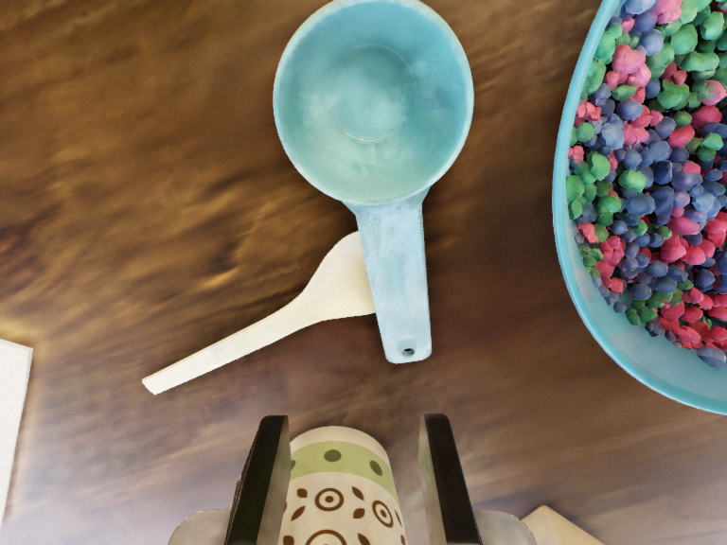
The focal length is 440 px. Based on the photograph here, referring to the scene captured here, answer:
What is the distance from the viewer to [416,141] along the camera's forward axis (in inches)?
6.30

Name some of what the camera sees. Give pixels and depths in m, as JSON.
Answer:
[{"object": "blue ladle", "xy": [364, 87], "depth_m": 0.157}, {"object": "blue bowl", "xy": [682, 372], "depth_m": 0.144}, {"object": "white spoon", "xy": [348, 272], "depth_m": 0.185}]

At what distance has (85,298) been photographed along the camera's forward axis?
0.193 meters

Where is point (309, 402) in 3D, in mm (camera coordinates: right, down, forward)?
(-27, 64, 217)

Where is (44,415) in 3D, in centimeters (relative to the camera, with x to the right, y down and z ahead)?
(-15.9, 7.1, 21.8)

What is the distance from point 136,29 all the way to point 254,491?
154 millimetres

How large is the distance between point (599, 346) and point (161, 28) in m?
0.224

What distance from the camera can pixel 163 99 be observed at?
161 millimetres

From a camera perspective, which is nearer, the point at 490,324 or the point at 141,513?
the point at 490,324

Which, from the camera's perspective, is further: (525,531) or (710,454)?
(710,454)

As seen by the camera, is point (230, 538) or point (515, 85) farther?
point (515, 85)

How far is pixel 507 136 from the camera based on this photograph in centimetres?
16.8

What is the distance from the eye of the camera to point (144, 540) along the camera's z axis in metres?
0.255

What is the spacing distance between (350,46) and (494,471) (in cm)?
21.8

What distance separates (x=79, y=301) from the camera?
0.634ft

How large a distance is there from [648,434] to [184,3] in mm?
285

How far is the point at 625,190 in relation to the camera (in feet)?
0.447

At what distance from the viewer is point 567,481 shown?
0.240 metres
